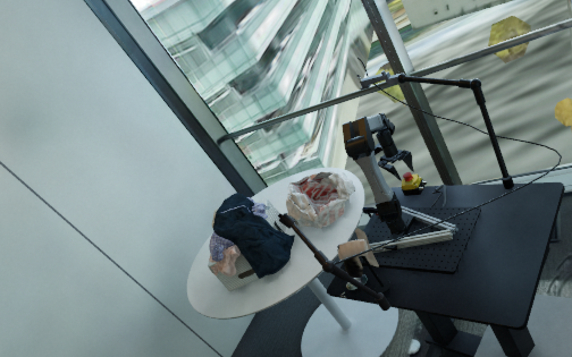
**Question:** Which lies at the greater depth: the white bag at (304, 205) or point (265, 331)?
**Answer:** point (265, 331)

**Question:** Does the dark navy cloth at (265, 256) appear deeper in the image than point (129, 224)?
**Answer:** no

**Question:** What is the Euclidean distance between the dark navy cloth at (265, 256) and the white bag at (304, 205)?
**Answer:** 32 centimeters

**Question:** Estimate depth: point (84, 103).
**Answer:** 255 centimeters

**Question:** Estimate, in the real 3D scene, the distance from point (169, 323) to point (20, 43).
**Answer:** 162 centimeters

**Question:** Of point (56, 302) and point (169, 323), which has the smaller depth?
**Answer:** point (56, 302)

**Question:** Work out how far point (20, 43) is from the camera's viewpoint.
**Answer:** 238 centimeters

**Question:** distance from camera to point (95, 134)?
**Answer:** 256 centimeters

